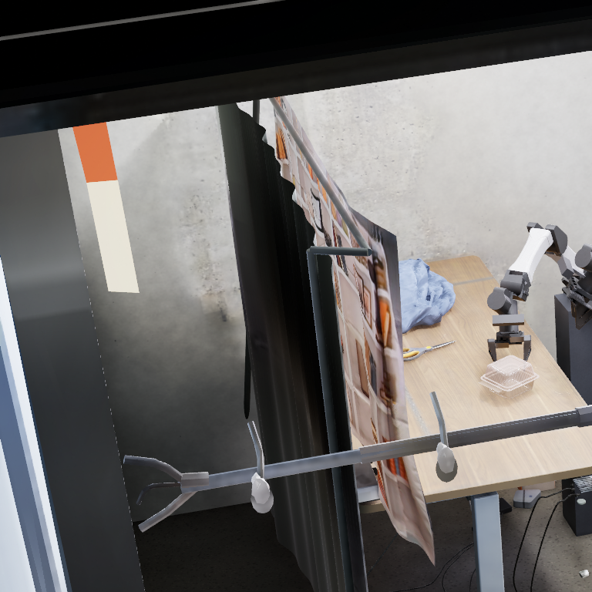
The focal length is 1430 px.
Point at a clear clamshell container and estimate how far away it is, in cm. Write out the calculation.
Position in the image: (511, 381)
Edge pixels: (489, 364), (530, 389)
Apparent size = sqrt((530 - 489)**2 + (389 - 364)**2) = 48 px
True size ~ 14.1 cm
Distance = focal length * true size / apparent size = 1430 * 14.1 / 48 = 420.1 cm
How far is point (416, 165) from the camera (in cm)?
493.3
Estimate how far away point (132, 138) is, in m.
4.767
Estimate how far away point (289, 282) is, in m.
4.069
